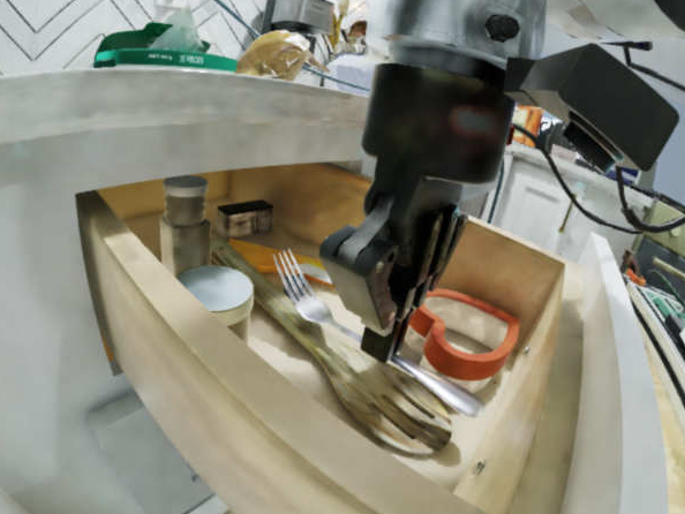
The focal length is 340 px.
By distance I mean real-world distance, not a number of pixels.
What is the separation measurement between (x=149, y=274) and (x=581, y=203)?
123.9 centimetres

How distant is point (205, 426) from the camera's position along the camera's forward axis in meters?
0.119

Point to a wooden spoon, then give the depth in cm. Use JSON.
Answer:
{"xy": [348, 377], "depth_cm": 23.3}

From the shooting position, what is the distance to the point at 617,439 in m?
0.063

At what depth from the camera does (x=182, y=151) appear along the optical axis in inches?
8.16

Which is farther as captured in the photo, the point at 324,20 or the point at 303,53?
the point at 324,20

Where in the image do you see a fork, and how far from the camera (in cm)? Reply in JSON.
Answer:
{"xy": [446, 386], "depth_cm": 20.0}

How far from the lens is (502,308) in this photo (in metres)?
0.304

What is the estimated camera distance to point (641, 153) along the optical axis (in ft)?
0.223

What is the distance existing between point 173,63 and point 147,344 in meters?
0.160

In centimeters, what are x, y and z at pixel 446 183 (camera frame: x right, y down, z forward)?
(5.5, -3.9, 17.3)

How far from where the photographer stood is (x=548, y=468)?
81 millimetres

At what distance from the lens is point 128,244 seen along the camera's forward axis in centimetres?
15.0

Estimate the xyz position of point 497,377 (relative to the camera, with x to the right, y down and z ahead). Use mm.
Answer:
(137, 106, 268)

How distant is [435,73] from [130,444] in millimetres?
347

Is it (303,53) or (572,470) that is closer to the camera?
(572,470)

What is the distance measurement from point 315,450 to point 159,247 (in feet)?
1.128

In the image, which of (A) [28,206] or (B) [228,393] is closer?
(B) [228,393]

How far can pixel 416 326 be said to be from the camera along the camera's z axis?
0.274 meters
